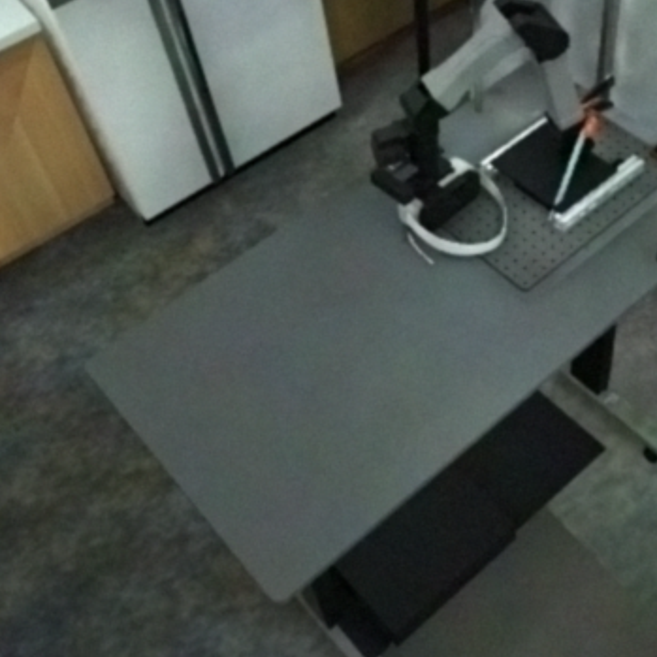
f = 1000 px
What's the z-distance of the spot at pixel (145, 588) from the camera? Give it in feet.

about 9.0 ft

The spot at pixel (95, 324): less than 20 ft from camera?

yes

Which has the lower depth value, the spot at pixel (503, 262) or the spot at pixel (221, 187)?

the spot at pixel (503, 262)

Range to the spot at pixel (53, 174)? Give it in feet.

about 10.7 ft

